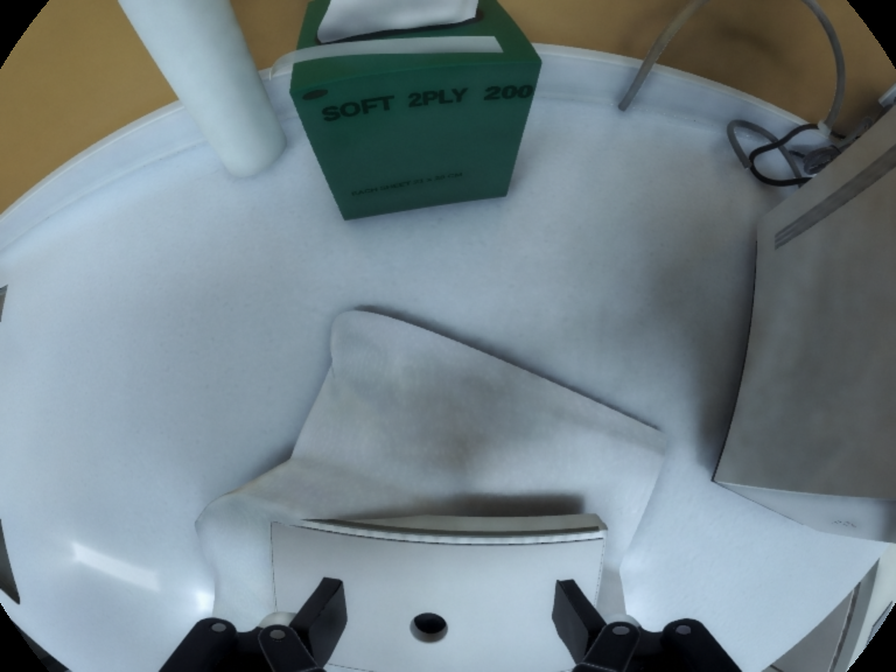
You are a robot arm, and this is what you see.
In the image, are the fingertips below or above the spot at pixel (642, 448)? Below
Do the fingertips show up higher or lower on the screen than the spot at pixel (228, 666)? Higher
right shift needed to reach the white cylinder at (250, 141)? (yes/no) No
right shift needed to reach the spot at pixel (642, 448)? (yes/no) Yes
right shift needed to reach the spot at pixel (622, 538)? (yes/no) Yes
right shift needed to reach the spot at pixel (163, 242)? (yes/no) No
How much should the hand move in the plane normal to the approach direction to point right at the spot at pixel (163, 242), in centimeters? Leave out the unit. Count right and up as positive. -24, 20
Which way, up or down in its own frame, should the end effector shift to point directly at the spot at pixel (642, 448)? up
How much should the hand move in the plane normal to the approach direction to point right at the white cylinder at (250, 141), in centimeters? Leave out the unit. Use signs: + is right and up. -15, 26
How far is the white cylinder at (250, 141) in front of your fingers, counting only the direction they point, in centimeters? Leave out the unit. 6
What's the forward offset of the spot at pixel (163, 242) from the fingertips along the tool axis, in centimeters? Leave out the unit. 8
